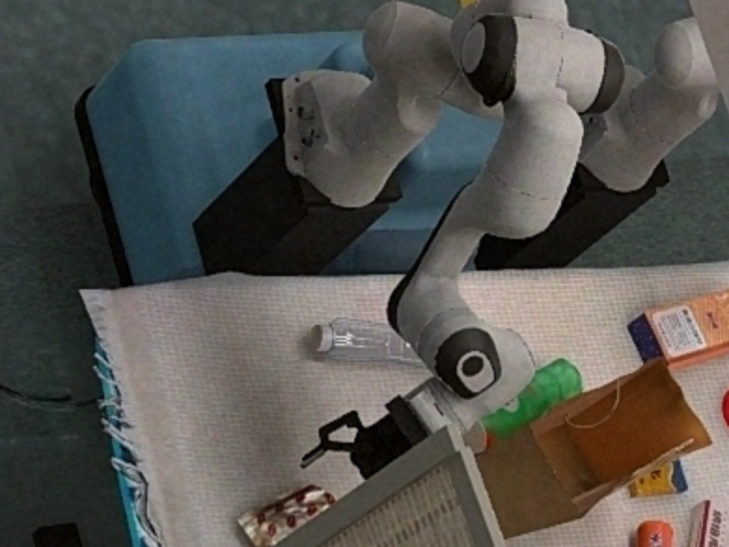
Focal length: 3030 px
the depth at the long white box at (x=709, y=531), in m?
4.51 m
The orange cookie box at (x=705, y=329) — depth, in m?
4.65 m
In the actual world, the long white box at (x=709, y=531) is how far from the orange cookie box at (x=705, y=329), in m?
0.33 m
Looking at this photo, what's the depth of the brown paper bag at (x=569, y=463), in m?
4.49 m
